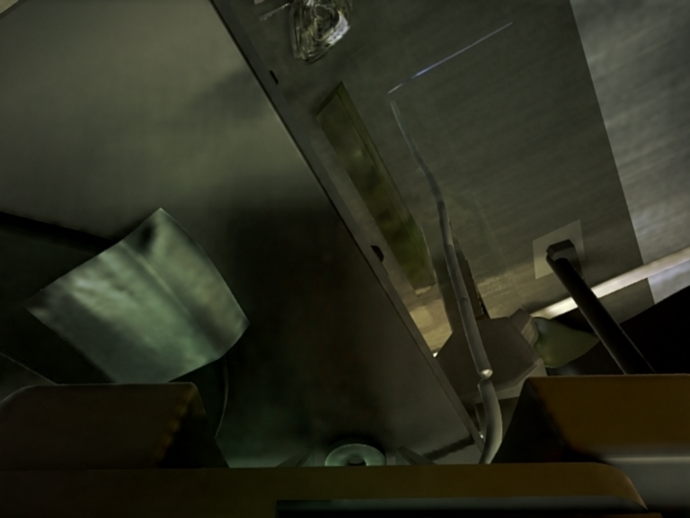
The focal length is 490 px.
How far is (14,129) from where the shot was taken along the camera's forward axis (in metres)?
0.10

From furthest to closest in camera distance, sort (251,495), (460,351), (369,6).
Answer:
(369,6)
(460,351)
(251,495)

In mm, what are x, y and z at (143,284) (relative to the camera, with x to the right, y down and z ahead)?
(-47, 6, 114)

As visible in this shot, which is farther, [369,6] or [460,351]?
[369,6]

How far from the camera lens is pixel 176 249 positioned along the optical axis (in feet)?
0.38

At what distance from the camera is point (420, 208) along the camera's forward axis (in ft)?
3.44

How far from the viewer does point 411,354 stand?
13.9 centimetres

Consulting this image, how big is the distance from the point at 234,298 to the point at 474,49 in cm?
89.0

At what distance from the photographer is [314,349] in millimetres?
137

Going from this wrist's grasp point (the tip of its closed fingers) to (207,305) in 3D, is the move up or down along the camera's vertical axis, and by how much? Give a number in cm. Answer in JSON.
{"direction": "up", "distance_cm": 5.2}

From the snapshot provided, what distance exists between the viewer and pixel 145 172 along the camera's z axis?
110 mm

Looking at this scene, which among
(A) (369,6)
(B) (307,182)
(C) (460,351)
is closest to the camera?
(B) (307,182)

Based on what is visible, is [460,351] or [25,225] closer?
[25,225]

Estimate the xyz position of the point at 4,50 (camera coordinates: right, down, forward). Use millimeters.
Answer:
(-67, -41, 96)

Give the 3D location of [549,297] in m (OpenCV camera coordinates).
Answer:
(0.493, 0.092, 1.174)

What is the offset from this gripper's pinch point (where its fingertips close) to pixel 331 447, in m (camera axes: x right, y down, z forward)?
(-0.008, -0.002, 0.003)

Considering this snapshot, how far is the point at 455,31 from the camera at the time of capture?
0.87 m

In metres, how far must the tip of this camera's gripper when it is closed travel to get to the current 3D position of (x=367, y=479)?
0.12

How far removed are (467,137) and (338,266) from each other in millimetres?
912

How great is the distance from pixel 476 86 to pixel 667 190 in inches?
19.04

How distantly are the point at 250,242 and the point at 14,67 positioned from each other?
0.194 feet

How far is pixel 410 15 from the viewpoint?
0.85m

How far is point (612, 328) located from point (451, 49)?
1.893 ft

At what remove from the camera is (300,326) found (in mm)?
133

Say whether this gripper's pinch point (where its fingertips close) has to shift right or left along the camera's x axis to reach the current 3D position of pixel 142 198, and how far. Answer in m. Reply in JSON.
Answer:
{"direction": "left", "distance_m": 0.050}

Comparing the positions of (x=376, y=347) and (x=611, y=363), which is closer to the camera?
(x=376, y=347)

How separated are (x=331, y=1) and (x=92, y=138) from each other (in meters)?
0.81
